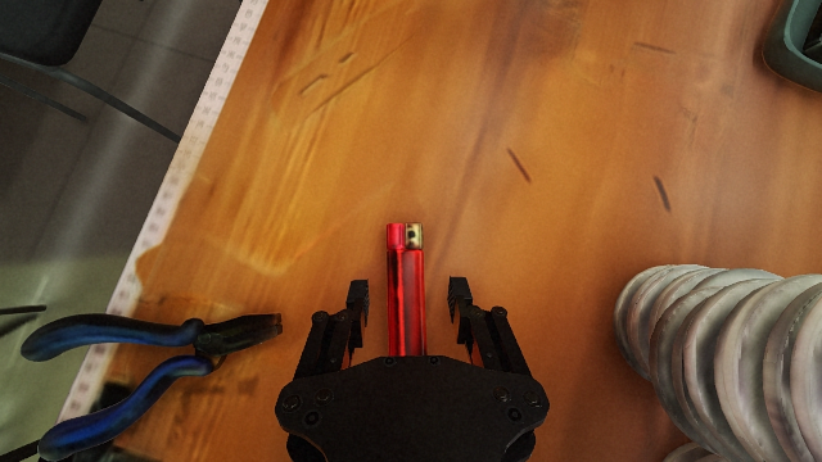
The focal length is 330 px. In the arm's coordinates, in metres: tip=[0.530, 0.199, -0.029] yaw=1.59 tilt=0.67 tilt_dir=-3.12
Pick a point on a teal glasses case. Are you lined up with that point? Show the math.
Teal glasses case: at (786, 60)
Spot straight below the gripper: (408, 287)
Error right in the image: about 0.230 m
Error up in the image: about 0.130 m
Image right, in the arm's axes = (cos(yaw), sin(yaw)) = (cos(1.59), sin(1.59)) = (-0.019, 1.000)
Image up, in the arm's axes = (-sin(yaw), cos(yaw)) = (-1.000, -0.019)
Move = error right * image right + error up * image up = 0.230 * (-0.019, 1.000) + 0.130 * (-1.000, -0.019) = (-0.134, 0.228) m
Goal = tip + move = (0.530, 0.199) + (-0.134, 0.228) = (0.396, 0.427) m
Length of the move = sqrt((-0.134)^2 + 0.228^2) = 0.264 m
Lined up (within 0.02 m)? 0.264 >= 0.02, so no
